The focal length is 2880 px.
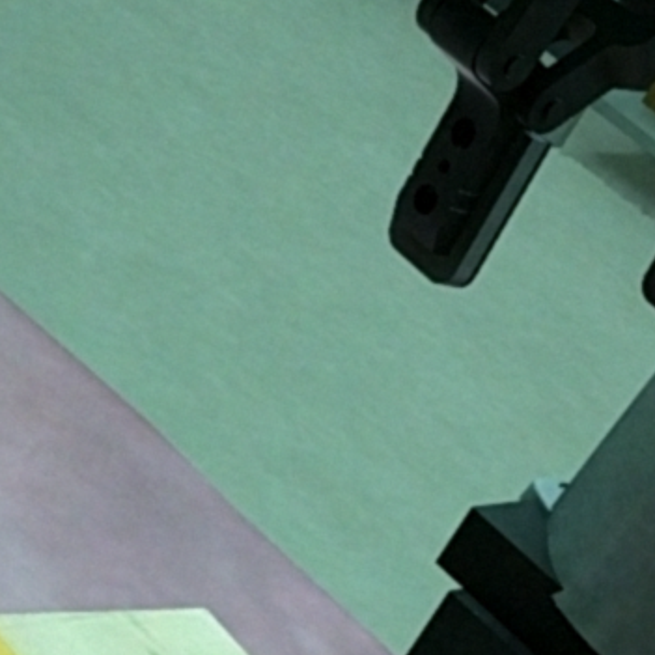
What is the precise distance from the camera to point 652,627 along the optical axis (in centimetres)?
102.4

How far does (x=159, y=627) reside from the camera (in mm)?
902

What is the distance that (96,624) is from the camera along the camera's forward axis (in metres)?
0.883

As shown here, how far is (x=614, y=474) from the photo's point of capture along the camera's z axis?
1067 millimetres

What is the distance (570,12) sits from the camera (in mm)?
570

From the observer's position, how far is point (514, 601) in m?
1.062

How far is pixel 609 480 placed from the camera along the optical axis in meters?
1.069
